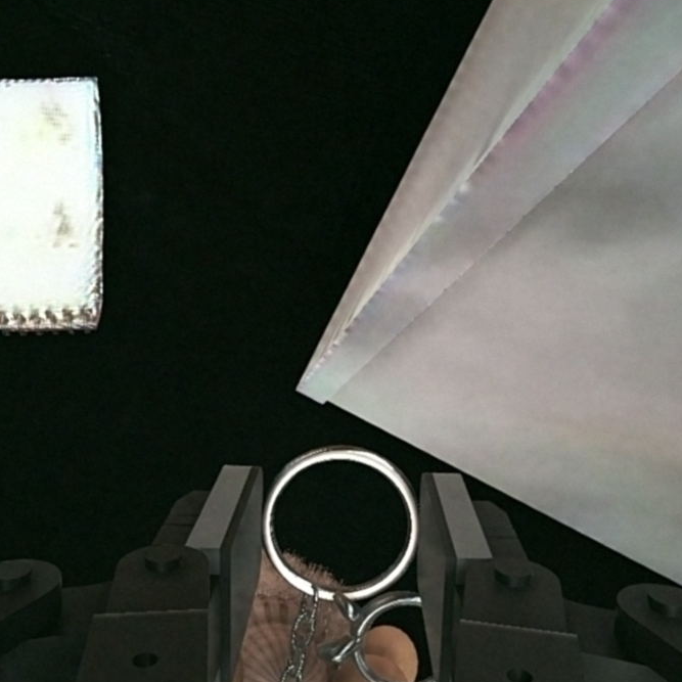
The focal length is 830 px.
Query: Between the spot at pixel (585, 33) and the spot at pixel (294, 655), which is at greater depth? Use a full sentence.
Result: Of the two, the spot at pixel (585, 33) and the spot at pixel (294, 655), the farther is the spot at pixel (294, 655).
Query: Between the spot at pixel (644, 562) and the spot at pixel (470, 436), which is at greater depth? Use a full sentence.
Result: Of the two, the spot at pixel (644, 562) and the spot at pixel (470, 436), the farther is the spot at pixel (644, 562).
Query: Between the spot at pixel (521, 389) and the spot at pixel (556, 54), which is at greater depth? Use a full sentence.
Result: Of the two, the spot at pixel (521, 389) and the spot at pixel (556, 54), the farther is the spot at pixel (521, 389).
Query: For this image, determine the depth of the spot at pixel (442, 458). Use a full sentence.
Result: Along the camera's viewing axis, the spot at pixel (442, 458) is 17.0 in out.
Query: Straight-line distance, the spot at pixel (294, 655) to the spot at pixel (585, 33)? Use a full sentence.
Result: distance from the spot at pixel (294, 655) to the spot at pixel (585, 33) is roughly 4.9 in
Query: Estimate the true distance between the spot at pixel (644, 562) and the spot at pixel (470, 436). Use a full sentence.
Result: As the crow flies, the spot at pixel (644, 562) to the spot at pixel (470, 436) is 5.5 in.
Query: need distance the spot at pixel (442, 458) to the spot at pixel (556, 54)
Use a full sentence.
Result: Measured in 3D, the distance from the spot at pixel (442, 458) to the spot at pixel (556, 54) is 11.8 in.
